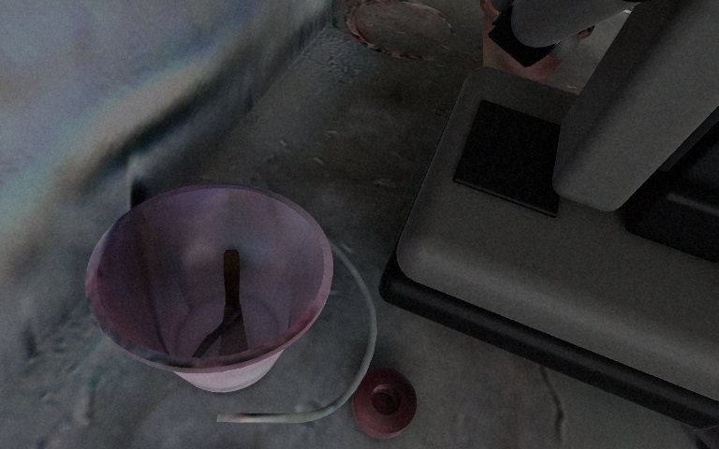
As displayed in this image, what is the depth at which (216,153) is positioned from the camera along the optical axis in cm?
86.6

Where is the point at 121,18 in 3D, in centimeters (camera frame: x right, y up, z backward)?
(-29.5, 25.6, -54.0)

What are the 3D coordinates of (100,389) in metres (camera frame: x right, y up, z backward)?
(-0.352, -0.225, -0.593)

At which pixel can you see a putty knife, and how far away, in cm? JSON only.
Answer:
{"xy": [232, 285], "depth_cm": 62.3}

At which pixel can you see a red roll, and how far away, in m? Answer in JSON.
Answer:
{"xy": [380, 411], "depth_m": 0.613}

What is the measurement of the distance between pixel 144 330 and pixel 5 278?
17.1cm

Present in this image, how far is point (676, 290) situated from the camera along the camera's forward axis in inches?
21.53

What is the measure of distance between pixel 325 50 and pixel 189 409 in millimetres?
880

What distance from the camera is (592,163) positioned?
52.8 centimetres

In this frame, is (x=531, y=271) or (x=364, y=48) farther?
(x=364, y=48)

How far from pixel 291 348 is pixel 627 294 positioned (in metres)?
0.459

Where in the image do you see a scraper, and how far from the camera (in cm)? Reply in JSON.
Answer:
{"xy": [223, 327], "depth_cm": 60.6}

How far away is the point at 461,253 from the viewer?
54.6 cm

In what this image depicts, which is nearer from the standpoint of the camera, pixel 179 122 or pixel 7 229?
pixel 7 229

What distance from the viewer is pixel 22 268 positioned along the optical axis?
1.769 ft

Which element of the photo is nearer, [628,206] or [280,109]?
[628,206]

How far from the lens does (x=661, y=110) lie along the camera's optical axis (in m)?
0.453

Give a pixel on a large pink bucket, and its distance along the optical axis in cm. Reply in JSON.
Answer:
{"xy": [154, 311], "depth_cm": 58.4}

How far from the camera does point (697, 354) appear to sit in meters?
0.507

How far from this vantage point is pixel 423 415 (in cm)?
62.1

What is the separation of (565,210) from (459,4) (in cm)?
98.2
